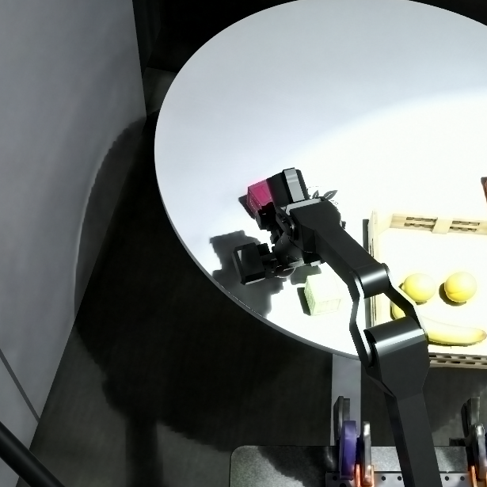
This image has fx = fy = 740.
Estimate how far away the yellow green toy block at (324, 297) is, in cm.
133.2
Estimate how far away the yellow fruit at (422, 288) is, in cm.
129.5
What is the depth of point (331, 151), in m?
1.519
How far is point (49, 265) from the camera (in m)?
1.725
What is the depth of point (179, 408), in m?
1.906
